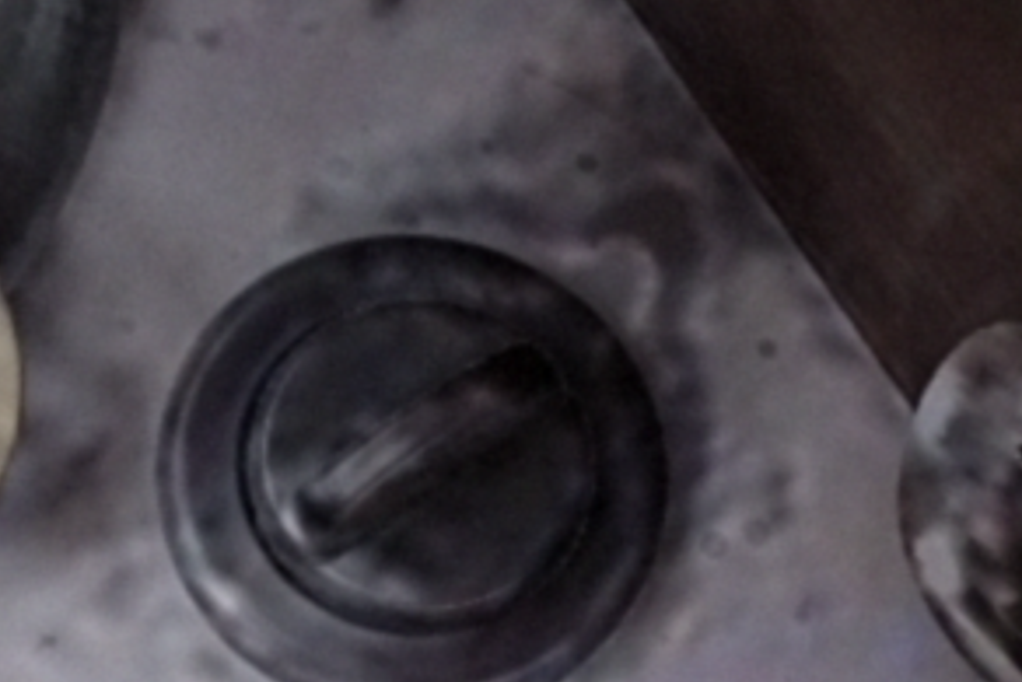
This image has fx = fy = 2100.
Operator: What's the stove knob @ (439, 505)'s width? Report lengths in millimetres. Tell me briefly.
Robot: In reality, the stove knob @ (439, 505) is 35 millimeters wide.
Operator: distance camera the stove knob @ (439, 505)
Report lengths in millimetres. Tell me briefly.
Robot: The stove knob @ (439, 505) is at a depth of 213 millimeters.
